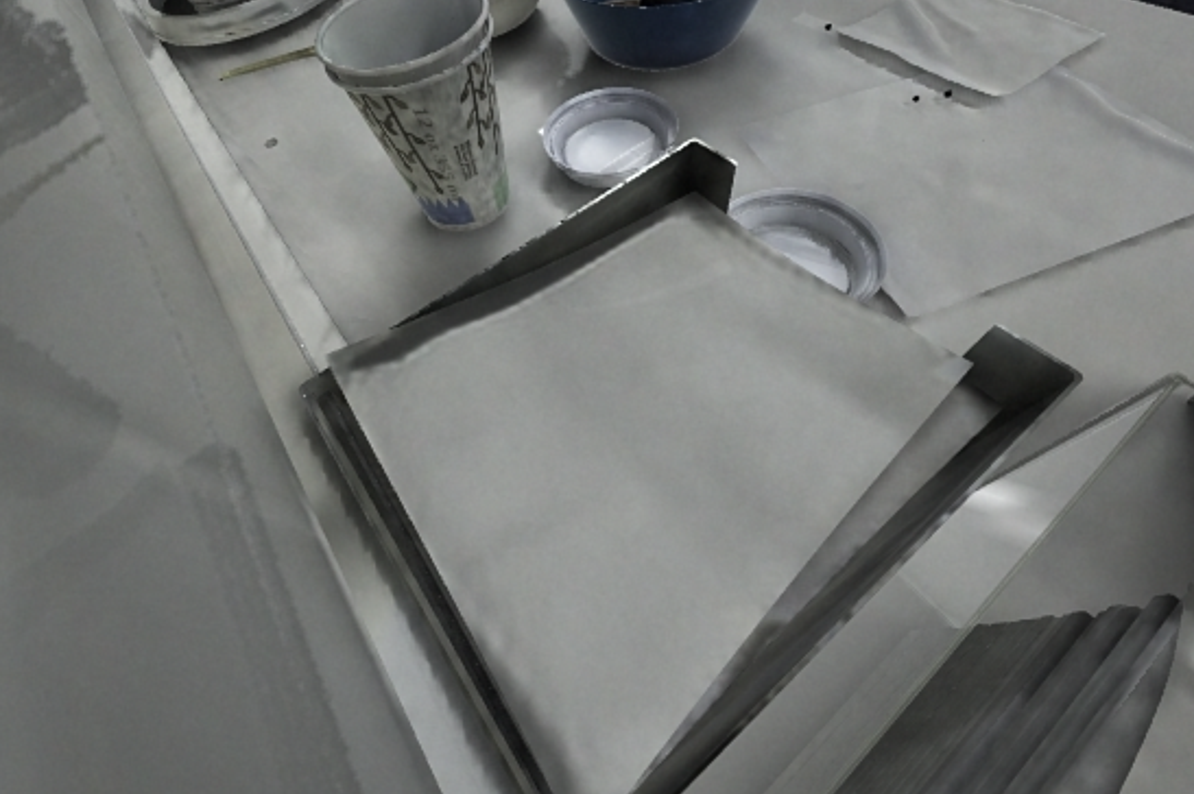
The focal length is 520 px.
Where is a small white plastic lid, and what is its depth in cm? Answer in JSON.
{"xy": [627, 140], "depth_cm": 37.1}
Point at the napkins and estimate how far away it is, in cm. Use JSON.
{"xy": [664, 358], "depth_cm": 17.5}
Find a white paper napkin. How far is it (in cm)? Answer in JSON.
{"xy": [880, 147], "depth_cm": 33.8}
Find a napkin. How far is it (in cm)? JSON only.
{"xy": [972, 46], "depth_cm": 37.8}
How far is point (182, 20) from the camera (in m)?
0.526
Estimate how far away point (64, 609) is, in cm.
6.1
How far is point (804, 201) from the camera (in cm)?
30.5
